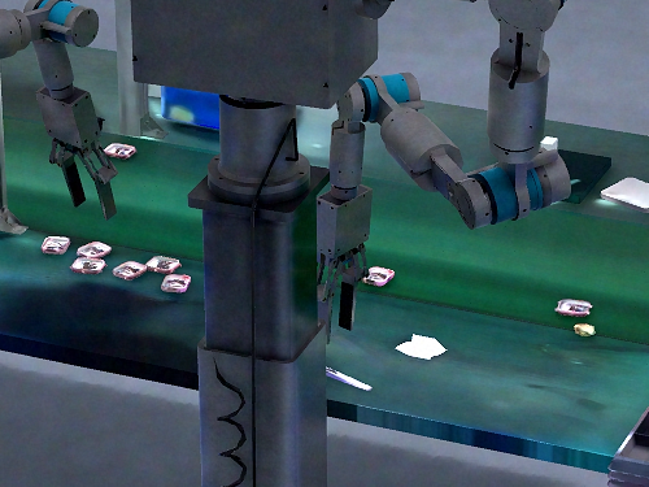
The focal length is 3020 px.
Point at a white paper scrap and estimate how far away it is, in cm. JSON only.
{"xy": [421, 351], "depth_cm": 438.5}
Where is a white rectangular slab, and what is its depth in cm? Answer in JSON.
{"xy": [622, 190], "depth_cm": 485.1}
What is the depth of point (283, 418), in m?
4.026
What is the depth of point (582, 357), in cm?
436.0
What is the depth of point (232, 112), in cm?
389.3
